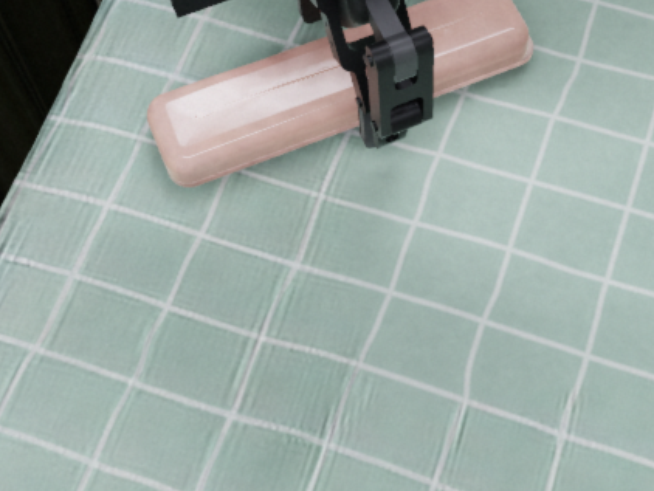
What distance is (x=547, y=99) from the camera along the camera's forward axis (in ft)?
1.842

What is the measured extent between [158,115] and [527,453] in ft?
0.762

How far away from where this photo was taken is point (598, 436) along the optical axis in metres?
0.485

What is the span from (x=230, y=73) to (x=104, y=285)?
0.388 feet

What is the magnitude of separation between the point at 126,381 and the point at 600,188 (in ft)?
0.785

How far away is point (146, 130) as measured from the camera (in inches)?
22.21

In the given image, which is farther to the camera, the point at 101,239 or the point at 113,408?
the point at 101,239

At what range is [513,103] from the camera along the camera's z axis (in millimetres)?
562

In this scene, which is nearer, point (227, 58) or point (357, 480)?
point (357, 480)

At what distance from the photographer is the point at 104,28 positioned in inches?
23.59

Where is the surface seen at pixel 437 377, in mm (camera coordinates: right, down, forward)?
(49, 58, 499)

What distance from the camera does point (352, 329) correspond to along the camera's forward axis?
512mm

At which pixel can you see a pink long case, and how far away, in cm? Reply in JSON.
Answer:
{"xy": [208, 109], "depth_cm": 54.2}

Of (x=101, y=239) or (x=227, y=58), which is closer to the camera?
(x=101, y=239)

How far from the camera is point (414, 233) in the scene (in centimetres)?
53.3

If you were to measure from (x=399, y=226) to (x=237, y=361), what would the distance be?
0.099 m

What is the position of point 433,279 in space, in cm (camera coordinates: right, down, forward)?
(4.9, 1.6, 52.1)

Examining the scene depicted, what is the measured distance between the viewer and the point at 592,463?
480 mm
